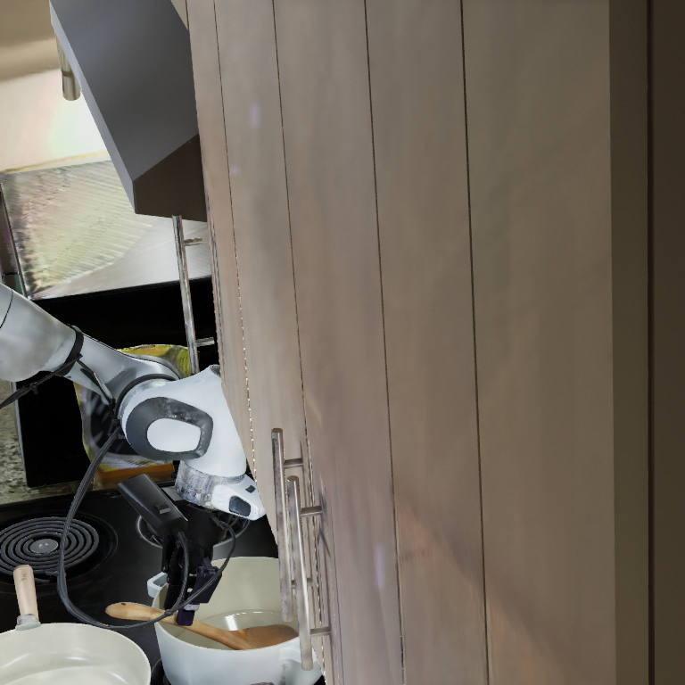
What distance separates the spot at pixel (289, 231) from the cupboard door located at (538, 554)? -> approx 0.82 m
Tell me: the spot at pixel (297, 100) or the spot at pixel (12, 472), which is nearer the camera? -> I'd say the spot at pixel (297, 100).
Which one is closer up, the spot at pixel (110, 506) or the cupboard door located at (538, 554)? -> The nearer one is the cupboard door located at (538, 554).
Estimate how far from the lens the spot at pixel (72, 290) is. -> Approximately 3.69 m.
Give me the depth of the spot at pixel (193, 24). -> Approximately 2.53 m.
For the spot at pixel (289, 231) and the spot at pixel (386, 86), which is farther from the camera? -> The spot at pixel (289, 231).
